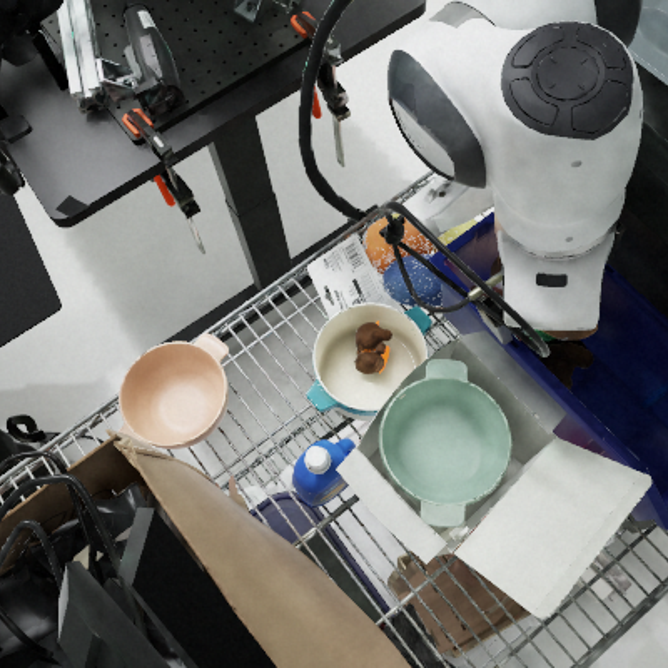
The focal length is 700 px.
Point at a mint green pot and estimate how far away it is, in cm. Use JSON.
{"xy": [461, 458], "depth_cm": 67.1}
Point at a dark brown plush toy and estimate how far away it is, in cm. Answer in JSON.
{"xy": [371, 354], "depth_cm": 78.9}
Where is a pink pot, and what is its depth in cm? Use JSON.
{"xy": [177, 386], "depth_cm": 82.5}
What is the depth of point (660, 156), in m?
0.555
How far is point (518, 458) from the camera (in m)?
0.755
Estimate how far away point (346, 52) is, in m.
0.966
